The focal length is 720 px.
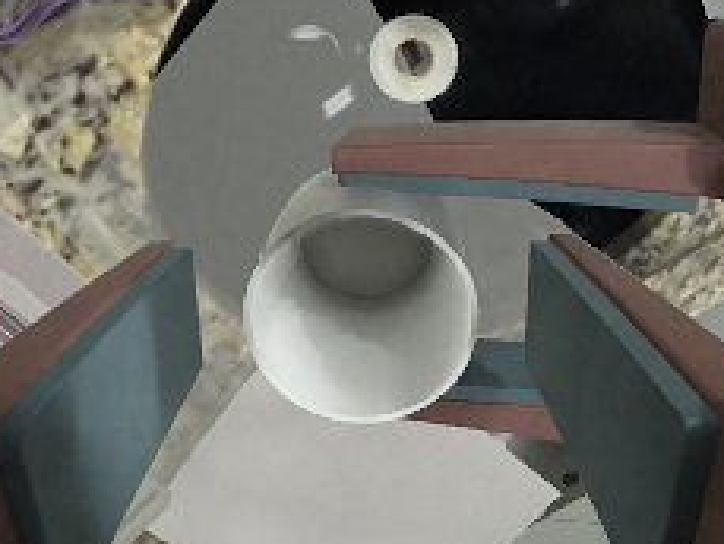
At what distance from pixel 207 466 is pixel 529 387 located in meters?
0.309

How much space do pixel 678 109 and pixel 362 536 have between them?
34.0cm

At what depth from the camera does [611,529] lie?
0.064 meters

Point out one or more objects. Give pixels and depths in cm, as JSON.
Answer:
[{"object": "small cup", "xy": [358, 264], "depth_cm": 15.3}]

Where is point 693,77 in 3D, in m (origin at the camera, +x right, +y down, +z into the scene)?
(0.209, -0.128, 0.417)

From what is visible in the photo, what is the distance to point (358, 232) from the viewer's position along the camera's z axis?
151 millimetres

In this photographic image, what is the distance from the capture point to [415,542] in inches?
17.44

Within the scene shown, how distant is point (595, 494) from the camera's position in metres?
0.070

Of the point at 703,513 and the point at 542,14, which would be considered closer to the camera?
the point at 703,513

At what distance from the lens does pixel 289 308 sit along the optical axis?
14.0 cm

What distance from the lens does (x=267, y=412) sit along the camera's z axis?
0.390m

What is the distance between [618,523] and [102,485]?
50mm

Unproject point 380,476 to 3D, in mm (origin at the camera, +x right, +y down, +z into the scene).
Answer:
(11, 121, 418)

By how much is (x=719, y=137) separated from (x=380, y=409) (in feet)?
0.240

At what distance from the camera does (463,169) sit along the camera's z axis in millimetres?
113

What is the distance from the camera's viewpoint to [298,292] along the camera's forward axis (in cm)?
14.8
